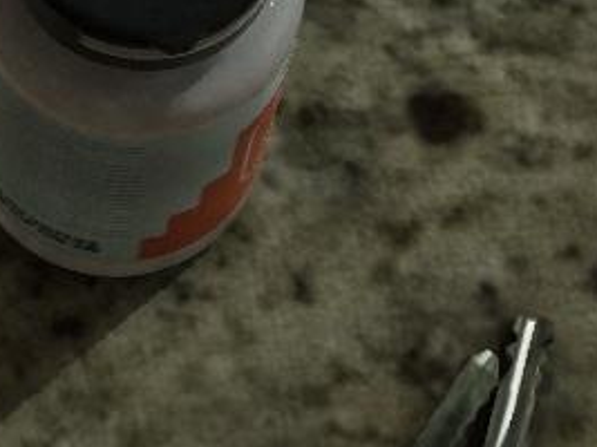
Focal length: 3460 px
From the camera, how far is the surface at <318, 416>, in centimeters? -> 58.1 cm
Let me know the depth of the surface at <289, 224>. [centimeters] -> 59.0 cm
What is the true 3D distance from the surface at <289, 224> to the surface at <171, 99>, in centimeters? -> 8.9 cm
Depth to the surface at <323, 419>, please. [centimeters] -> 58.1 cm
